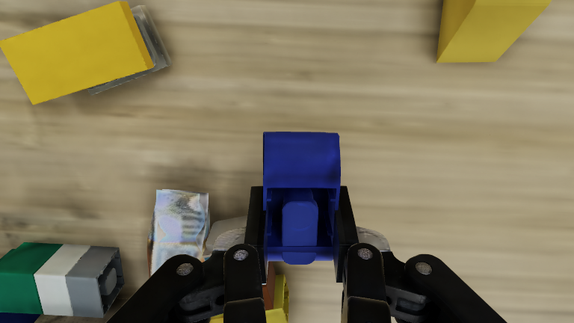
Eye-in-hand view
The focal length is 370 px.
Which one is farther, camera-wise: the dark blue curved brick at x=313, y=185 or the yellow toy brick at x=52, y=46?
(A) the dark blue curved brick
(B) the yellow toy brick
B
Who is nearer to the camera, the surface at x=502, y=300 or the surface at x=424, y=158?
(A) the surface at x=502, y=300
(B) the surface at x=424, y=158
B
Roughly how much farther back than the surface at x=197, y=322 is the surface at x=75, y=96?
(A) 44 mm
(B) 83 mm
B
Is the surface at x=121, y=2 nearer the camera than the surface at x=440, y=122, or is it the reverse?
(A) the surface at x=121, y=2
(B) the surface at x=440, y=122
A
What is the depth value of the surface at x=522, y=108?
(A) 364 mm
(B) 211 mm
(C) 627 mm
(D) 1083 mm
B
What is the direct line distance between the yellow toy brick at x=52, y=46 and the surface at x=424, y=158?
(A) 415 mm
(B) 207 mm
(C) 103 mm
B
